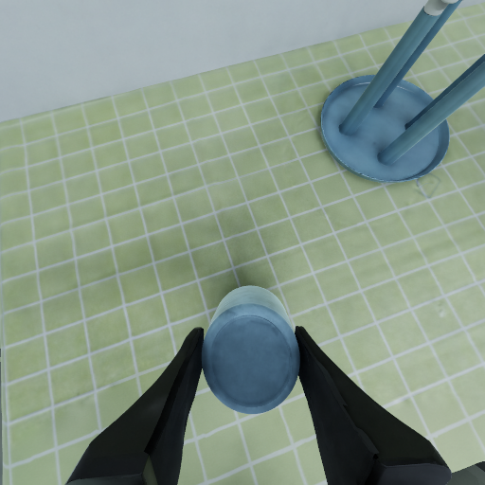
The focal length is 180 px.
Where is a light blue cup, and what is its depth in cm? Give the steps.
Pixel: (252, 358)
Endpoints: (202, 350), (299, 350)
Apparent span = 299 − 202 = 97 px
Actual span ≈ 5.5 cm
Depth = focal length × actual span ÷ apparent span = 180 × 5.5 ÷ 97 = 10.2 cm
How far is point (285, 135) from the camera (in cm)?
26.5
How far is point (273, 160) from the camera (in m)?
0.26
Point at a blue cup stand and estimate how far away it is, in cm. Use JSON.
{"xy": [385, 116], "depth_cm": 26.8}
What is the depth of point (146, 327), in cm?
21.2
